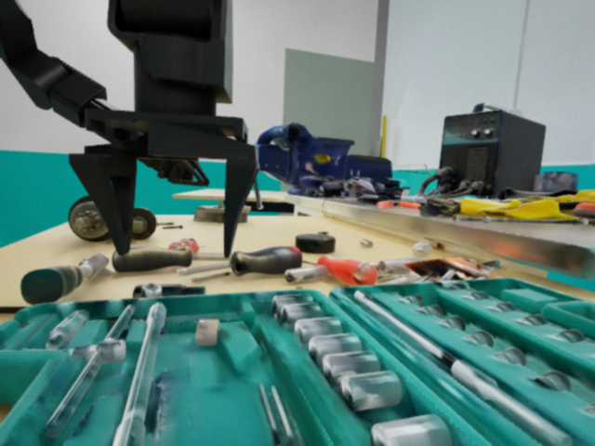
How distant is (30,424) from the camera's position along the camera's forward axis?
4.48 inches

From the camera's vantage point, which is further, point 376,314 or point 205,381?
point 376,314

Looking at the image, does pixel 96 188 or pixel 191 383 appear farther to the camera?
pixel 96 188

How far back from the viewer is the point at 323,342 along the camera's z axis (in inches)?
6.94

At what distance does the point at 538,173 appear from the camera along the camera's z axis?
1.476 meters

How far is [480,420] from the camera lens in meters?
0.126

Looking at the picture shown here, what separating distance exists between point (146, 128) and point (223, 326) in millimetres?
161

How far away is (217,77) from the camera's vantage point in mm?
233

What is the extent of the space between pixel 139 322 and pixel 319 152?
1165mm

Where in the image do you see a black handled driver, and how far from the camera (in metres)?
(271, 256), 0.372 metres

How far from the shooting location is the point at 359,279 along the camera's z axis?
0.336 m

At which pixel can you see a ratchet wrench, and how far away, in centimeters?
[58,277], 23.5 centimeters

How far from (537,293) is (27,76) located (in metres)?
1.070

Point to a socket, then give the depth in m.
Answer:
(381, 386), 0.146 m

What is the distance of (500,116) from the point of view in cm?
122.4

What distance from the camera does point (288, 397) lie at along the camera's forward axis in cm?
15.2

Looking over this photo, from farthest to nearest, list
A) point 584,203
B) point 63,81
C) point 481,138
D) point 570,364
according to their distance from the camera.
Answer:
point 481,138
point 63,81
point 584,203
point 570,364

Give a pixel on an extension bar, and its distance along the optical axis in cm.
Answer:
(126,429), 11.0 cm

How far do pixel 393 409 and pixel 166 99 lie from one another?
0.220 metres

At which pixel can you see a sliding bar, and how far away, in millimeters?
[105, 356], 162 millimeters

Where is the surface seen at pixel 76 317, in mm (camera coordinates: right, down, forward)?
(-124, 53, 198)

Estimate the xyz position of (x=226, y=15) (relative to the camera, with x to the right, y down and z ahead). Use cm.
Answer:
(-4.8, -13.9, 23.6)
